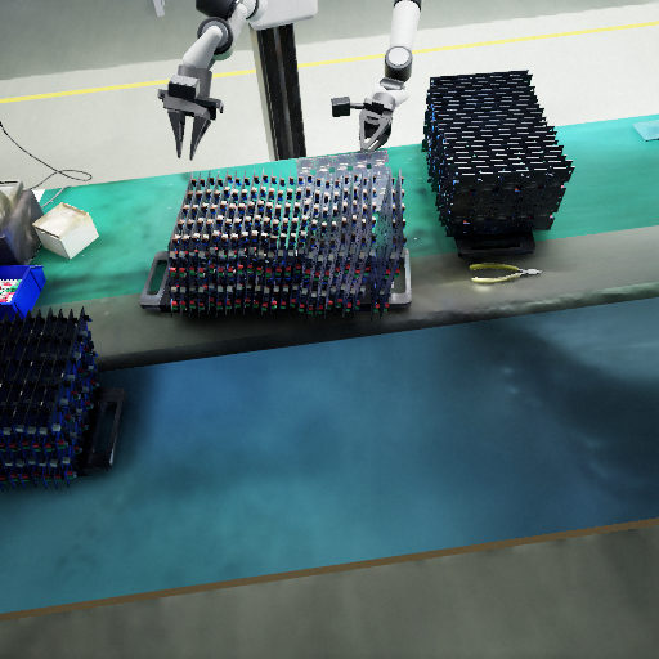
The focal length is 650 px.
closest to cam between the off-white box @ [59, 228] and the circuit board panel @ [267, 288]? Looks like the circuit board panel.
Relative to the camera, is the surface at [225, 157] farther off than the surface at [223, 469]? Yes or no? yes
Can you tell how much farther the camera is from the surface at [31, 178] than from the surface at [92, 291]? 5.1 feet farther.
